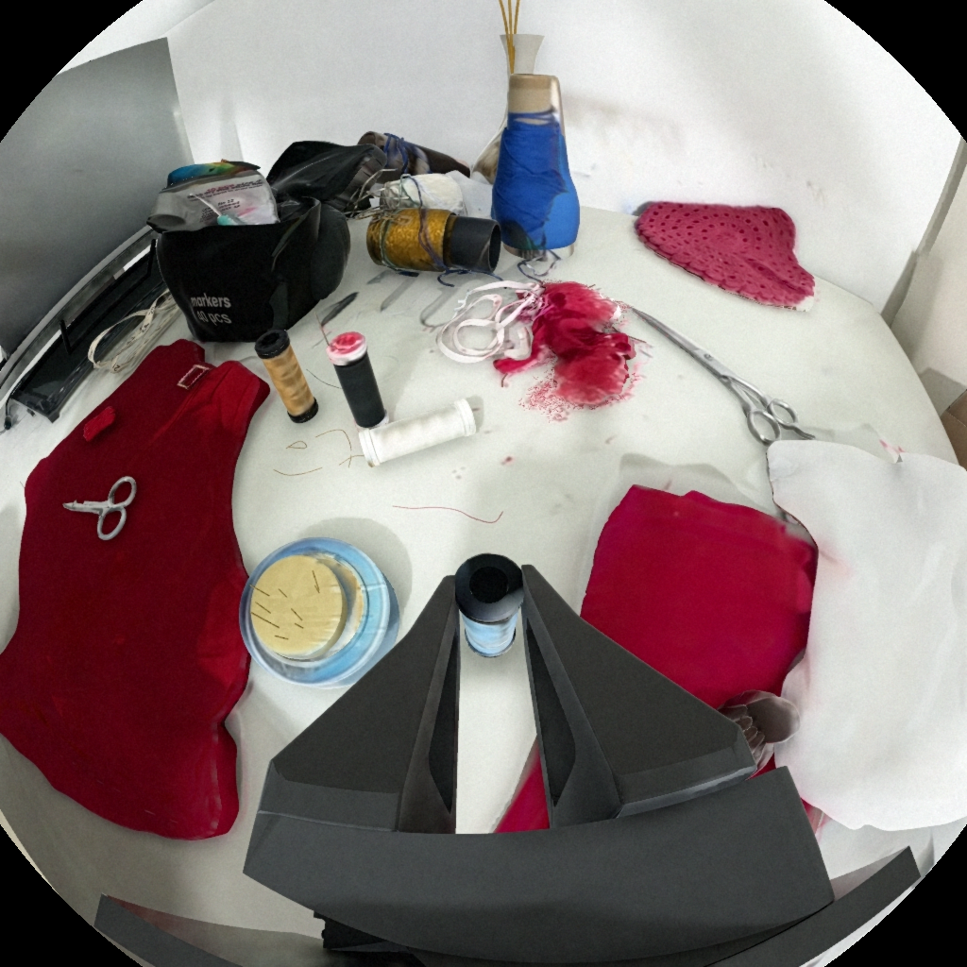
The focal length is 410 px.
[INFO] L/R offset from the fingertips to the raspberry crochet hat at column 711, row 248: 24.7 centimetres to the right
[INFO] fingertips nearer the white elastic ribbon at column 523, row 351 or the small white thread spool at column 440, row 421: the small white thread spool
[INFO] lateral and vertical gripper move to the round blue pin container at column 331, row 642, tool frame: 5.8 centimetres to the left; 3.9 centimetres down
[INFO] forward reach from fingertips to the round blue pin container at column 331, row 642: 0.8 centimetres
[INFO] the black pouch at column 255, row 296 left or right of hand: left
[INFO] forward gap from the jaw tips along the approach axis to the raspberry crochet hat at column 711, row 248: 31.6 centimetres
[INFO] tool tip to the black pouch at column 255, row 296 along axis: 20.1 centimetres
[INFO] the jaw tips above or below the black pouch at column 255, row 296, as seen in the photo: below
